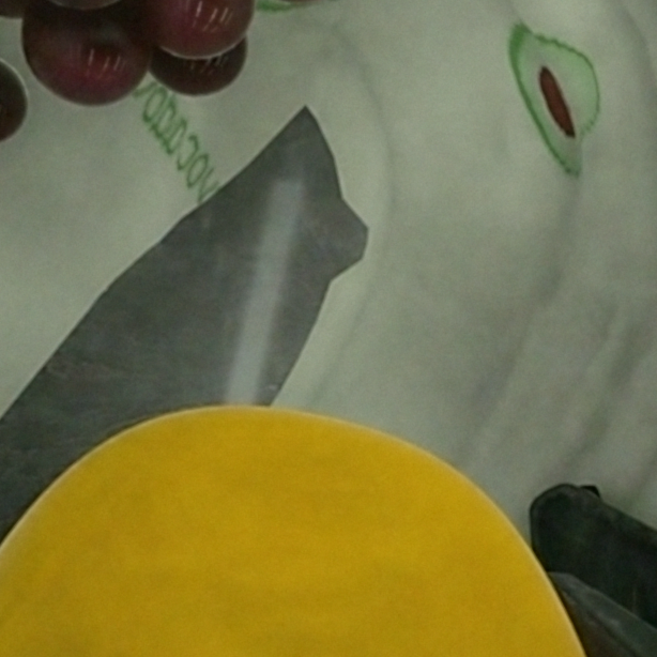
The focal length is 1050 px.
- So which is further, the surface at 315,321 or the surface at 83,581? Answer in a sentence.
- Checking the surface at 315,321 against the surface at 83,581, the farther from the camera turns out to be the surface at 315,321.
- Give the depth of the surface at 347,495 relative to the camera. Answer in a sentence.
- Along the camera's viewing axis, the surface at 347,495 is 10.1 cm out.
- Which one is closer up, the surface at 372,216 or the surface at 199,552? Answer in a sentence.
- The surface at 372,216 and the surface at 199,552 differ in depth, and the closer of them is the surface at 199,552.
